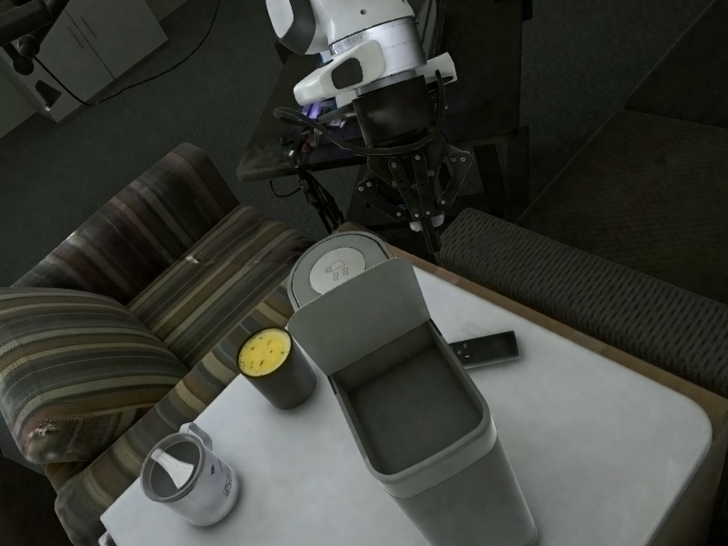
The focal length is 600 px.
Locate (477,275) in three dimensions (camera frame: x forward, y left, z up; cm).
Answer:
(104.9, -19.6, -0.4)

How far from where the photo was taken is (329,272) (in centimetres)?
61.2

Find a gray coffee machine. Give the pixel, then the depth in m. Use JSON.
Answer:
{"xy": [479, 527], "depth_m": 0.572}

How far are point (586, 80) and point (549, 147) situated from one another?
37.8cm

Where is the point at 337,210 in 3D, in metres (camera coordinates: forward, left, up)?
(1.312, 0.059, 0.136)

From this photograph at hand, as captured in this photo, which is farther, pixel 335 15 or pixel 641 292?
pixel 641 292

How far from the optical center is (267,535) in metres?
0.78

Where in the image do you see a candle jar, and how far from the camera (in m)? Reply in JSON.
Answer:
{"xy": [254, 356], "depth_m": 0.859}

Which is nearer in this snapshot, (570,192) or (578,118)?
(570,192)

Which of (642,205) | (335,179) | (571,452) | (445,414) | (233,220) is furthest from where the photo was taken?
(335,179)

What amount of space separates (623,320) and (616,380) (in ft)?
0.47

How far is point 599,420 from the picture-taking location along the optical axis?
73.7cm

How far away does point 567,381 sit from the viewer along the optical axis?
0.78 metres

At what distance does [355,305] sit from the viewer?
18.67 inches

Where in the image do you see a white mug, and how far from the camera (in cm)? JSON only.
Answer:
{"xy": [213, 497], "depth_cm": 78.4}

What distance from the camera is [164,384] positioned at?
1166 millimetres

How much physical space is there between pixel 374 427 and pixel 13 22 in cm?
81.8

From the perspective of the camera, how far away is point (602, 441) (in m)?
0.72

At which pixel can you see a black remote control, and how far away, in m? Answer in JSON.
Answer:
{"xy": [479, 349], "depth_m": 0.839}

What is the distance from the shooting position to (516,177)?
188.7 cm

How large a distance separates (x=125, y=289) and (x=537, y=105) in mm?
1595
